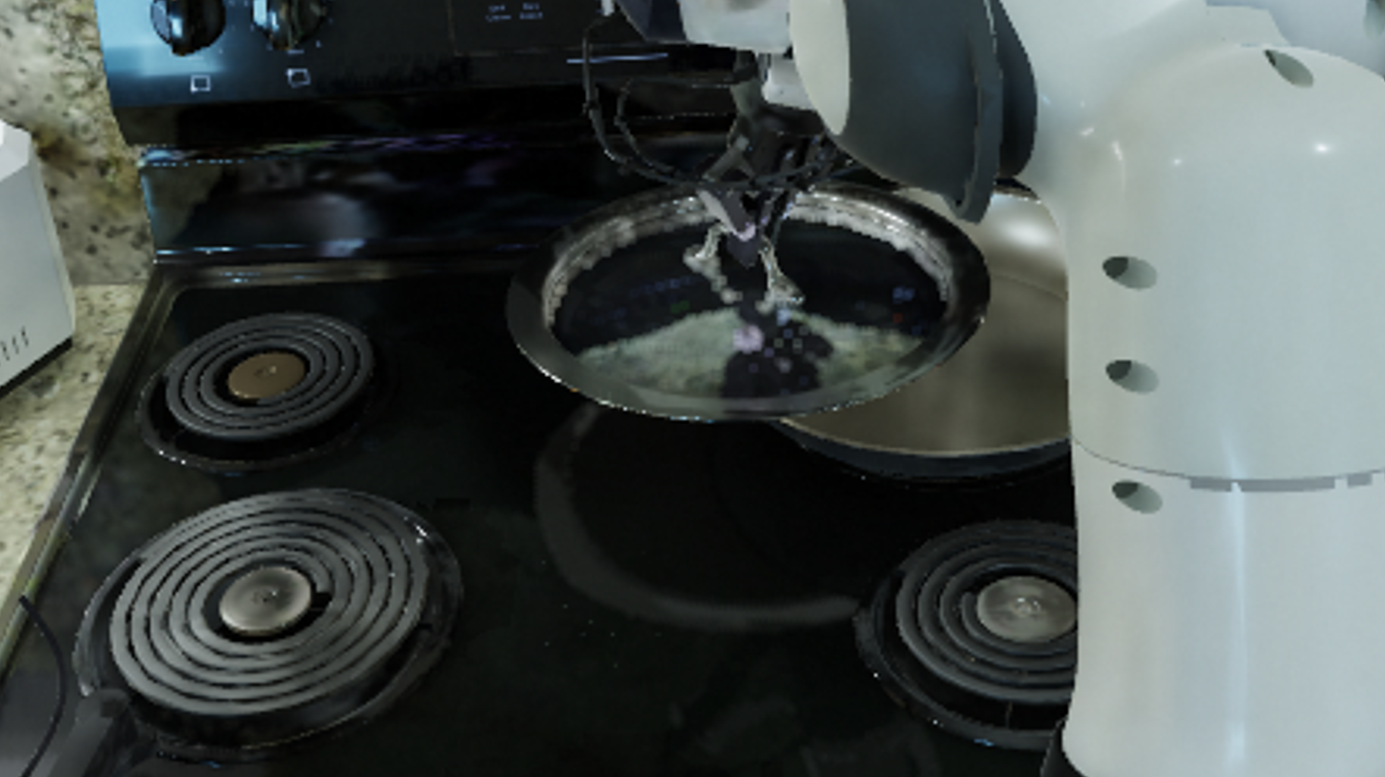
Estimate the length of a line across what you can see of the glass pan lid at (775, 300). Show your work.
Real size ≈ 30.9 cm
Edge pixels: (507, 311), (989, 293)
Size in the image = sqrt((989 - 507)^2 + (311 - 293)^2) = 482 px
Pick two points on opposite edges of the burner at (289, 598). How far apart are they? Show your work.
Real size ≈ 19.0 cm
Edge pixels: (113, 657), (422, 554)
Size in the image = sqrt((422 - 113)^2 + (657 - 554)^2) = 326 px
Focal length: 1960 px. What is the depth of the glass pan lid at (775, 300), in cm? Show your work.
Depth = focal length * real size / size in the image = 1960 * 30.9 / 482 = 125.7 cm
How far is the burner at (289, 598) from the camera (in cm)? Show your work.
Depth = focal length * real size / size in the image = 1960 * 19.0 / 326 = 114.2 cm
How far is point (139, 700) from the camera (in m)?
1.119
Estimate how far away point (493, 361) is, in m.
1.379
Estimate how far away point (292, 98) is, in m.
1.420
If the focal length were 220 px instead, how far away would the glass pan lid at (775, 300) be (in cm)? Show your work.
Depth = focal length * real size / size in the image = 220 * 30.9 / 482 = 14.1 cm
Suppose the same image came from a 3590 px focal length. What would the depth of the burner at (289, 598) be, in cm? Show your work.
Depth = focal length * real size / size in the image = 3590 * 19.0 / 326 = 209.2 cm
